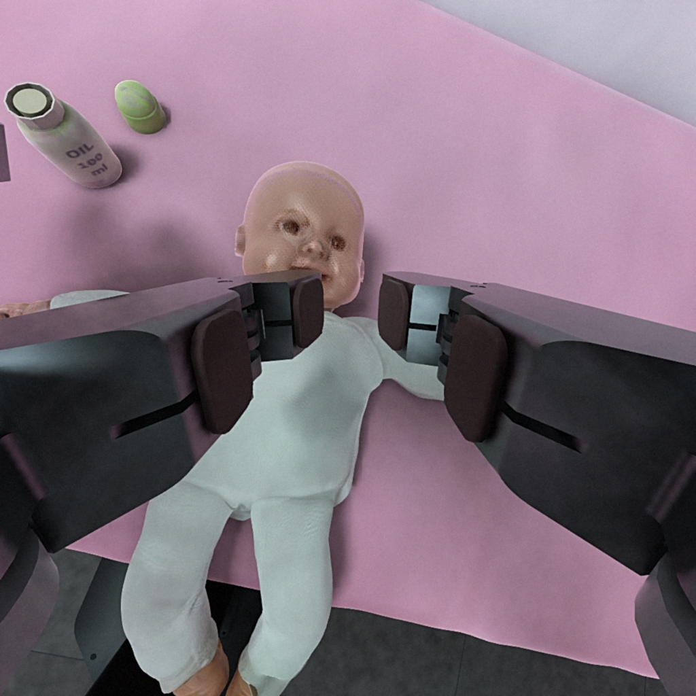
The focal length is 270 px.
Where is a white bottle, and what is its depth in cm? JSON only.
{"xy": [89, 168], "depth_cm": 27.2}
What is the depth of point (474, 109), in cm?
39.6
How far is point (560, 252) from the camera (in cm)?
37.9
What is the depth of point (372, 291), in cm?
32.7
